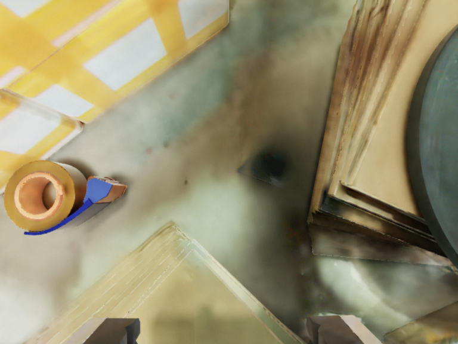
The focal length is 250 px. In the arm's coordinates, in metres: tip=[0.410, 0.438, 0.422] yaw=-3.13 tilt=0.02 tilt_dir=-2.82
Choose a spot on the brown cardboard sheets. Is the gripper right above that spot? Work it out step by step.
Brown cardboard sheets: at (351, 73)
Where the gripper would land: (223, 215)
Offset right in the picture: about 0.189 m
Offset up in the picture: about 0.217 m
Picture right, in the arm's axes = (cos(yaw), sin(yaw)) = (cos(-3.13), sin(-3.13)) = (-1.000, -0.012)
Picture up, in the arm's axes = (-sin(yaw), cos(yaw)) = (0.012, -1.000)
Move = offset right * picture right + offset up * picture up = 0.189 * (-1.000, -0.012) + 0.217 * (0.012, -1.000) = (-0.186, -0.219) m
New position = tip + move = (0.410, 0.438) + (-0.186, -0.219) = (0.224, 0.219) m
Distance to move = sqrt((-0.186)^2 + (-0.219)^2) = 0.287 m
Lined up (within 0.02 m)? 0.287 >= 0.02, so no
